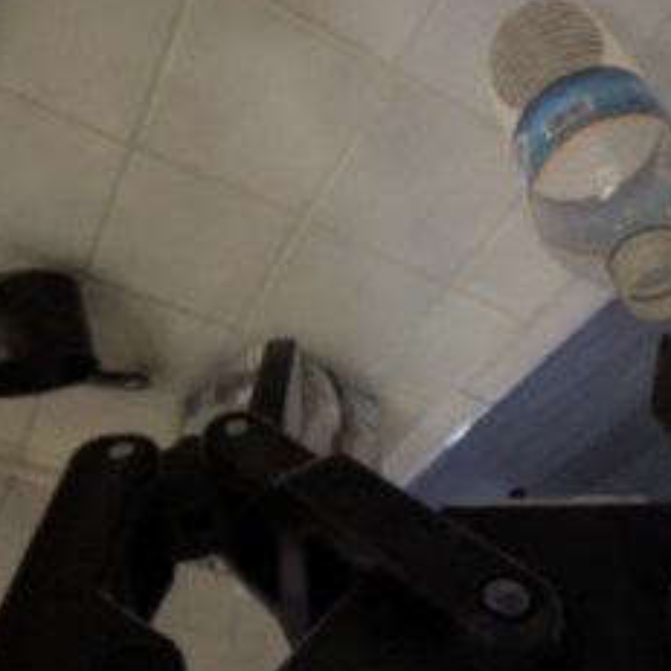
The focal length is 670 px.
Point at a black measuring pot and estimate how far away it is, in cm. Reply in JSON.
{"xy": [21, 350], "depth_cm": 38.8}
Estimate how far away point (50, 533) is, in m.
0.09
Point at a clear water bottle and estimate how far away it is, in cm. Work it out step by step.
Position in the image: (576, 100)
Opposite edges: (530, 211), (664, 107)
Apparent size = √((664 - 530)² + (211 - 107)²) = 170 px
Actual size ≈ 5.8 cm
Depth = focal length × actual size / apparent size = 670 × 5.8 / 170 = 22.9 cm
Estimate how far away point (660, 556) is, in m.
0.09
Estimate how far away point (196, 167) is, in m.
0.40
